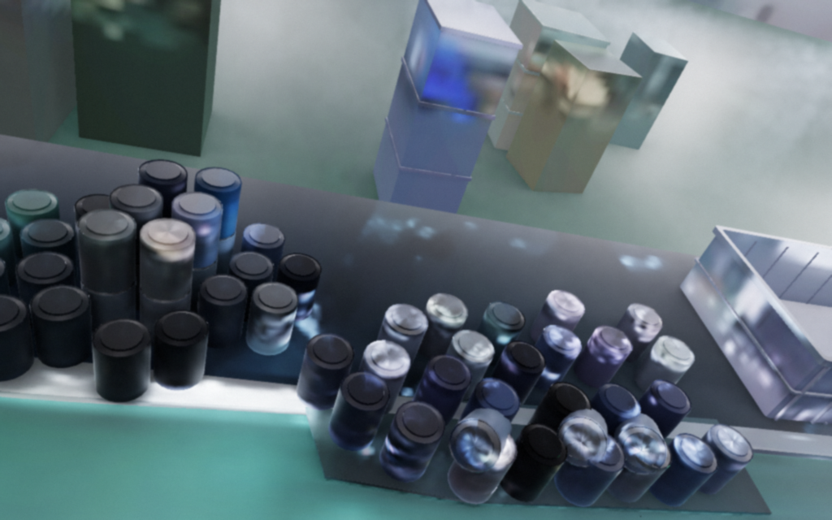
Work out how far the black cylinder seen at (x=110, y=354) is from the camera's viewpoint. Use inches. Answer: ~26.5in
Measure the black cylinder seen at (x=110, y=354) for me, longest side. Use inches. Answer: ~3.9in
